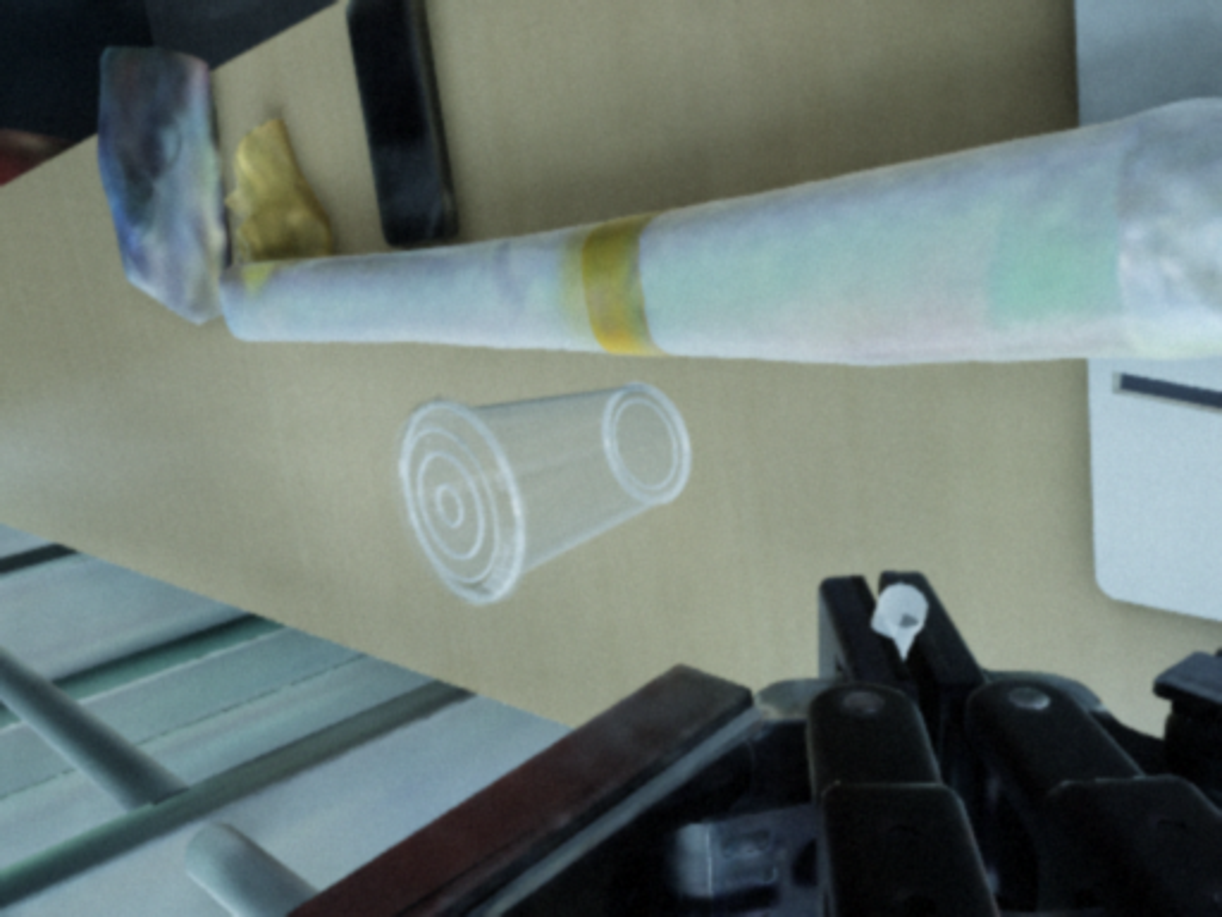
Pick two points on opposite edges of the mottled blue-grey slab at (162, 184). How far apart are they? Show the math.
True size ≈ 21.7 cm
Endpoints: (146, 48), (178, 314)
Apparent size = √((178 − 146)² + (314 − 48)²) = 268 px
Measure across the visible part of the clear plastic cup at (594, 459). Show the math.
True size ≈ 6.7 cm
Endpoints: (572, 391), (615, 525)
Apparent size = √((615 − 572)² + (525 − 391)²) = 141 px
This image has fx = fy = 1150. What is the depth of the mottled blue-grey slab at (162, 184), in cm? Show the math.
Depth = focal length × true size ÷ apparent size = 1150 × 21.7 ÷ 268 = 93.1 cm
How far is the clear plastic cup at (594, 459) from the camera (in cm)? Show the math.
Depth = focal length × true size ÷ apparent size = 1150 × 6.7 ÷ 141 = 54.6 cm
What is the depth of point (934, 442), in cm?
45.9
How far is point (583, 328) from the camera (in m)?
0.500
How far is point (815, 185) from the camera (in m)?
0.391
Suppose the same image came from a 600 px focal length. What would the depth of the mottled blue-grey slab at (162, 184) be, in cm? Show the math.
Depth = focal length × true size ÷ apparent size = 600 × 21.7 ÷ 268 = 48.6 cm
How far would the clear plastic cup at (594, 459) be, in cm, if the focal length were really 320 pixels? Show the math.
Depth = focal length × true size ÷ apparent size = 320 × 6.7 ÷ 141 = 15.2 cm
